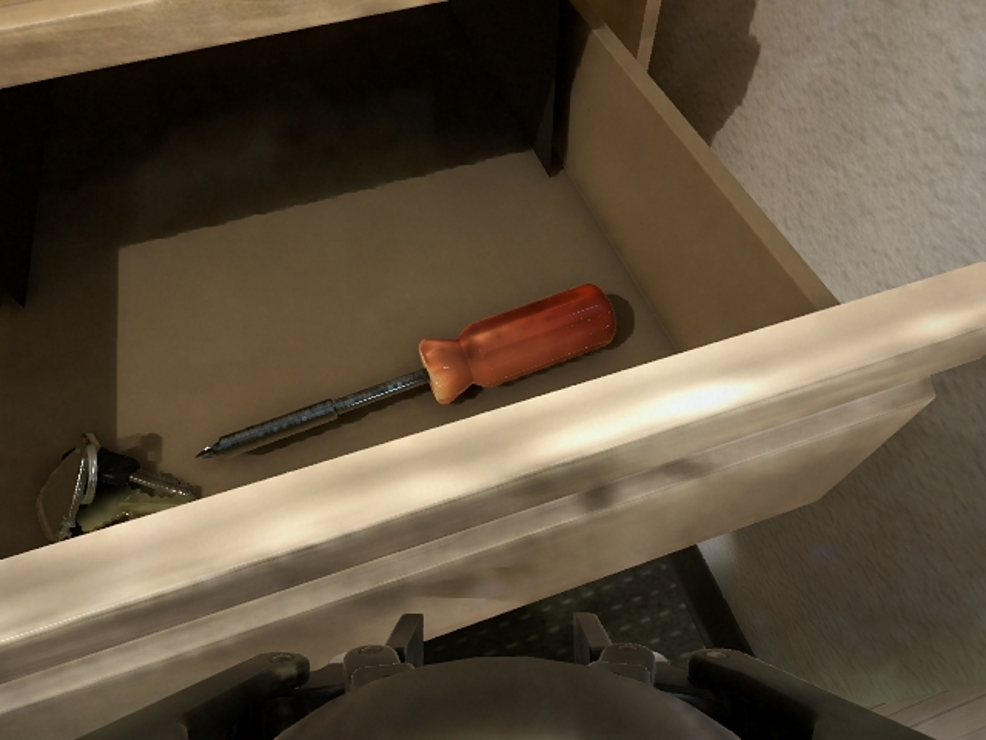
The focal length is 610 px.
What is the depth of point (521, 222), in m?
0.344
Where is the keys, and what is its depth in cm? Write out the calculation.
Position in the image: (102, 504)
Endpoints: (98, 442), (120, 517)
Apparent size = √((120 - 98)² + (517 - 442)²) = 78 px
Physical size ≈ 3.2 cm
Depth = focal length · physical size / apparent size = 610 · 3.2 / 78 = 25.0 cm
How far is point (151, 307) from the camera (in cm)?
31.9
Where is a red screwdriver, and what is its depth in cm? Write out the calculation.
Position in the image: (529, 338)
Endpoints: (197, 455), (612, 309)
Apparent size = √((612 - 197)² + (455 - 309)²) = 440 px
Physical size ≈ 18.7 cm
Depth = focal length · physical size / apparent size = 610 · 18.7 / 440 = 25.9 cm
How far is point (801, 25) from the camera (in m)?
0.340
